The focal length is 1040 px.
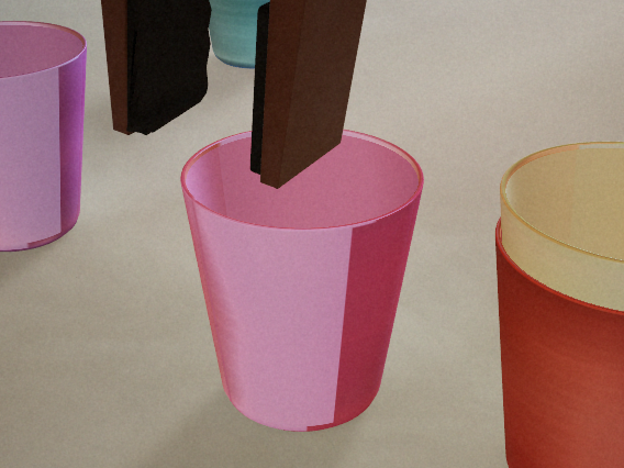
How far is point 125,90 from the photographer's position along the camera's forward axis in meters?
0.221

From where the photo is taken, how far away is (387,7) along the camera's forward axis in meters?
0.778

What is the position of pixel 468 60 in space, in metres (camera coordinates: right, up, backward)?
(0.101, 0.112, -0.673)

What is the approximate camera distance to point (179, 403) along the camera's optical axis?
359mm

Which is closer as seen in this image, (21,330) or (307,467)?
(307,467)

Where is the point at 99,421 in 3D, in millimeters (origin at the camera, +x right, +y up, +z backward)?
(-71, -63, -350)

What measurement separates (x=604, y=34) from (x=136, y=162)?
14.30 inches

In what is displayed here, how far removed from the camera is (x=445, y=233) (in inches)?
18.44

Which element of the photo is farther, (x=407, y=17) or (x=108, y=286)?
(x=407, y=17)

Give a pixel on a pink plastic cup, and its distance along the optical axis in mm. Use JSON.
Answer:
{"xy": [296, 300], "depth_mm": 307}

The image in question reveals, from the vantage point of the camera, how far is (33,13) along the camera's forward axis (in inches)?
29.84

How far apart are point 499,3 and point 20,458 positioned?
567 millimetres

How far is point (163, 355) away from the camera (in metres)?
0.384

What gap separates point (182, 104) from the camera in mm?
236

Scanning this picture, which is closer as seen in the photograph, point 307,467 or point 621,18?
point 307,467

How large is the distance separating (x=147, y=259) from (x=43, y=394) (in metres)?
0.097

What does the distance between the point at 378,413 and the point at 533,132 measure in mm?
264

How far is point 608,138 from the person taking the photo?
0.563 m
